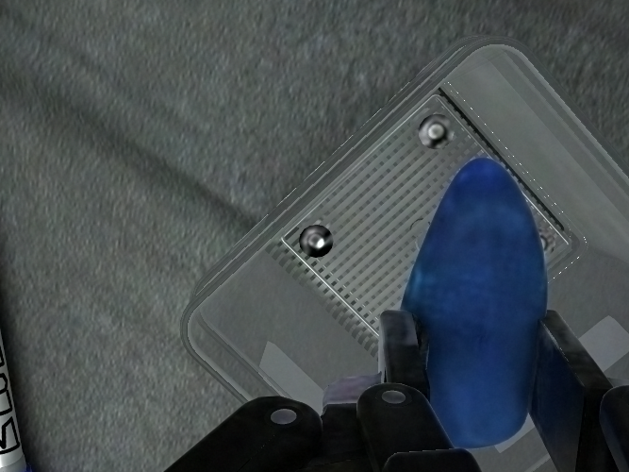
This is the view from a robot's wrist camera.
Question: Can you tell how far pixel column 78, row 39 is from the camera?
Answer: Roughly 24.9 centimeters from the viewpoint.

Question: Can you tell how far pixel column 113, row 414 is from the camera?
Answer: Roughly 28.7 centimeters from the viewpoint.

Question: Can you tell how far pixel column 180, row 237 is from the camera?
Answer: Roughly 26.4 centimeters from the viewpoint.

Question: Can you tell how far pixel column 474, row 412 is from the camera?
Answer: Roughly 16.7 centimeters from the viewpoint.

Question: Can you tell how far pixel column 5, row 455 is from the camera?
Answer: Roughly 27.4 centimeters from the viewpoint.

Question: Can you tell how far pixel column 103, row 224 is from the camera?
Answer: Roughly 26.4 centimeters from the viewpoint.

